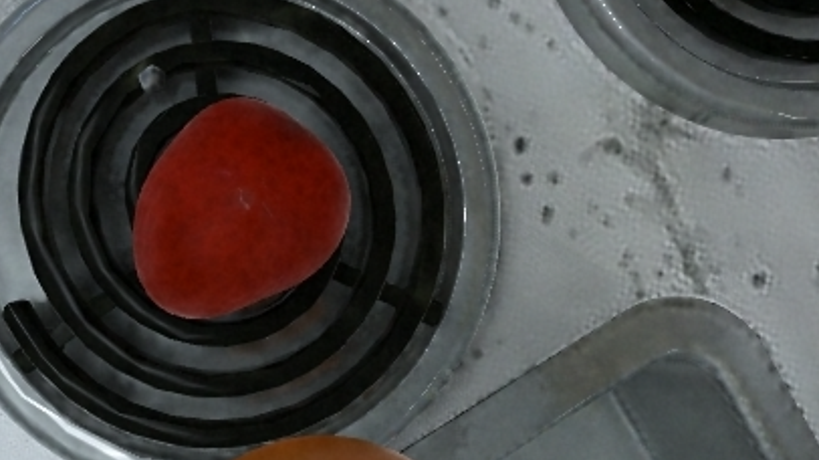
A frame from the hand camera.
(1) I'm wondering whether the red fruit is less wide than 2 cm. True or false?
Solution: false
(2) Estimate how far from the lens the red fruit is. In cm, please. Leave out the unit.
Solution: 16.6
